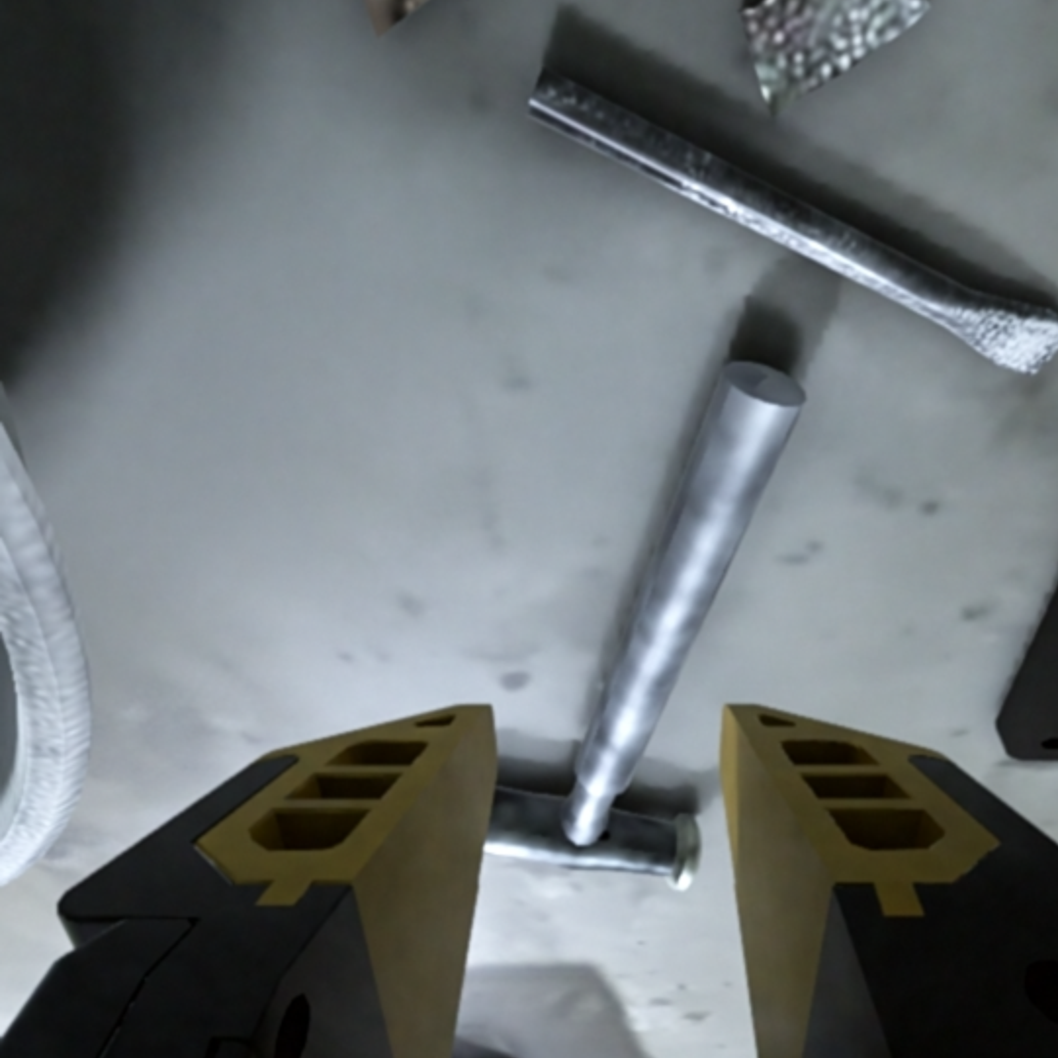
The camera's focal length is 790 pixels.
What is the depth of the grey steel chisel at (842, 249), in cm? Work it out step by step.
True size ≈ 13.0 cm
Endpoints: (530, 100), (1054, 351)
Size in the image = √((1054 − 530)² + (351 − 100)²) = 581 px
Distance from the camera = focal length × true size ÷ size in the image = 790 × 13.0 ÷ 581 = 17.7 cm
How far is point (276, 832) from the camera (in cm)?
8.9
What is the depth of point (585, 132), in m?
0.15
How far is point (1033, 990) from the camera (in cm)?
6.7
